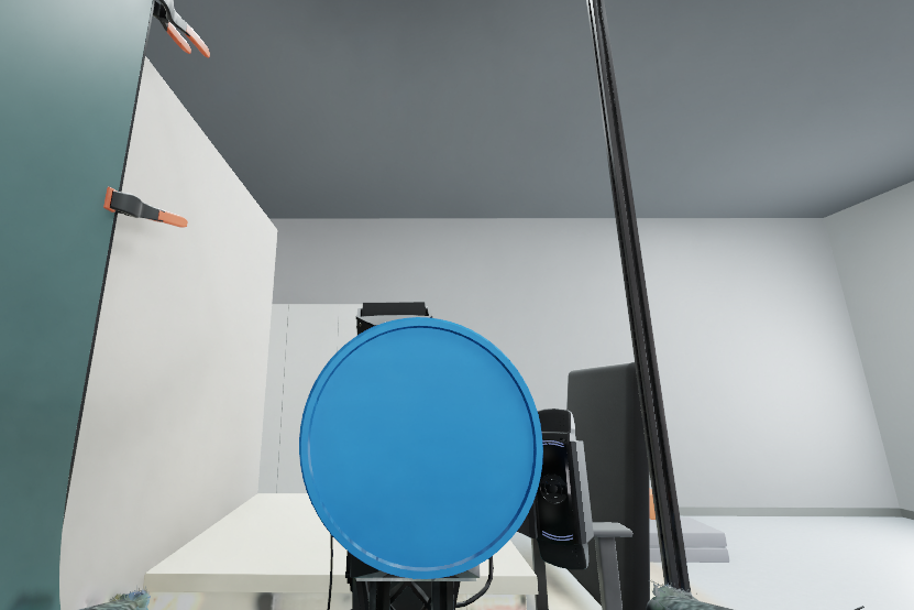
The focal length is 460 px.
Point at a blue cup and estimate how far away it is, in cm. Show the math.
Location: (410, 459)
Opposite edges: (299, 448), (543, 448)
Size in pixels = 543 - 299 = 244 px
True size ≈ 5.6 cm
Distance from the camera = focal length · true size / size in pixels = 460 · 5.6 / 244 = 10.6 cm
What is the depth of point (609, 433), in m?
1.093
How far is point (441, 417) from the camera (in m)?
0.109
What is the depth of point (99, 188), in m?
0.621
